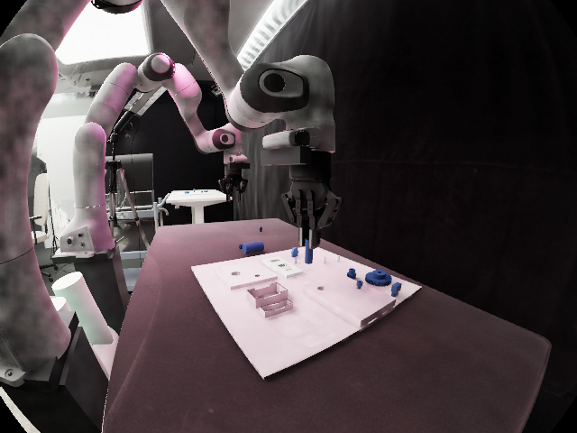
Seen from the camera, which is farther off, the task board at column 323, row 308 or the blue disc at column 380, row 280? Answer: The blue disc.
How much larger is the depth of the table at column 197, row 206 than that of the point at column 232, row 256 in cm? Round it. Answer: 139 centimetres.
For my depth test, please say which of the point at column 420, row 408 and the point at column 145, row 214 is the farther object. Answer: The point at column 145, row 214.
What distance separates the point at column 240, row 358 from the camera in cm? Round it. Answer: 26 centimetres.
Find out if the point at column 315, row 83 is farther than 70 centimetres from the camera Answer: No.
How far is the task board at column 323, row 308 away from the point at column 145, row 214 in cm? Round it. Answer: 159 centimetres.
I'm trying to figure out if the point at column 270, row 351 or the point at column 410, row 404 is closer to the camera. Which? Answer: The point at column 410, row 404.
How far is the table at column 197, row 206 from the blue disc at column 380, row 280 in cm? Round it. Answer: 189 centimetres.
